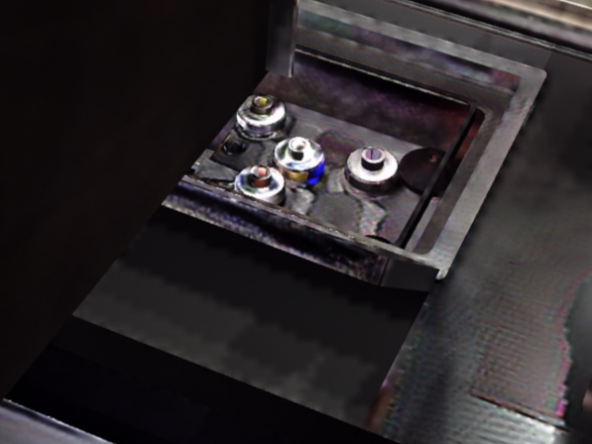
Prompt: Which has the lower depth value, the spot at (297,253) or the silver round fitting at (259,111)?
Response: The spot at (297,253).

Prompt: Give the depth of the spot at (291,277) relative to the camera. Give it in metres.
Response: Around 0.529 m.

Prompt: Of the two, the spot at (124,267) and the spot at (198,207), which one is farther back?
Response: The spot at (124,267).

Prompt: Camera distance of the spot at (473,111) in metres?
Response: Around 0.617 m.

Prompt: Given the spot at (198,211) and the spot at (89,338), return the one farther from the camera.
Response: The spot at (89,338).

